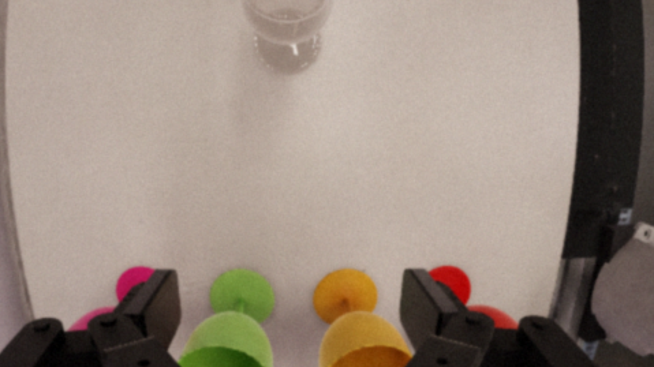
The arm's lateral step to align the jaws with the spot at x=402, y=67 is 0.121m to the right.
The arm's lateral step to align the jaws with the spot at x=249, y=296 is 0.045m to the left.
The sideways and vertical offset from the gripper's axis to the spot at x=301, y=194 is 0.014m to the right and 0.027m down.
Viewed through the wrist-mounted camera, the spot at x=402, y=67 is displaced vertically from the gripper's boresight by 0.111m up.
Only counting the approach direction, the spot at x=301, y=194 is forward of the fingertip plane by 0.294m.
